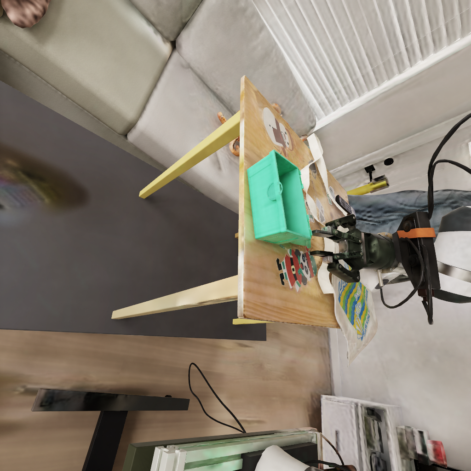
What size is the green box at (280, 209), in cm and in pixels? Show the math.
Real size: about 15.3 cm
Opposite edges: (273, 149), (284, 243)
Size in pixels = sqrt((284 - 273)^2 + (243 - 149)^2) = 95 px
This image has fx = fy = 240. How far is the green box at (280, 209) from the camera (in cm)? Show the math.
Depth = focal length * real size / size in pixels = 240 * 15.3 / 95 = 38.7 cm
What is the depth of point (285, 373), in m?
1.880
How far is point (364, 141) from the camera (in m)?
1.797
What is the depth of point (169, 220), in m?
0.917
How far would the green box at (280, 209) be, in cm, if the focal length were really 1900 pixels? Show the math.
Depth = focal length * real size / size in pixels = 1900 * 15.3 / 95 = 306.0 cm
